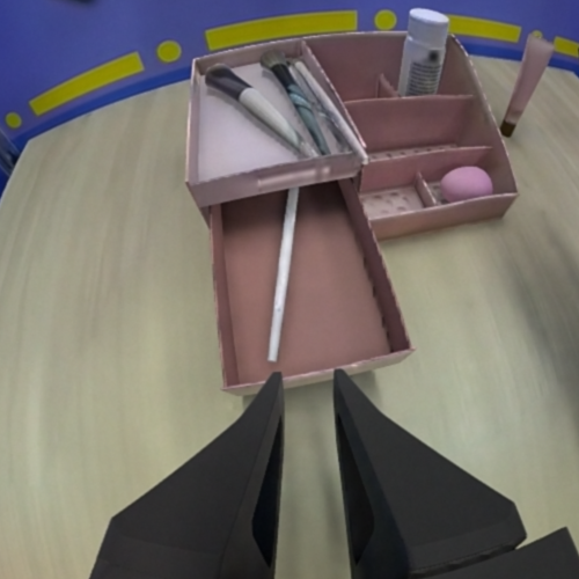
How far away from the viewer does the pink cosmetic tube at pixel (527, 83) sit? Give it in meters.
~0.234 meters
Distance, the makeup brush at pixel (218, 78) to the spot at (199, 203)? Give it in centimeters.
~11.7 centimeters
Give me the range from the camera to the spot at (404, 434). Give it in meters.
~0.060 meters
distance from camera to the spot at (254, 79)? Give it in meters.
~0.231 meters
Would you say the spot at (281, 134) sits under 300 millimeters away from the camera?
Yes
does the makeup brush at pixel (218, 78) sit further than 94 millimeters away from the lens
Yes
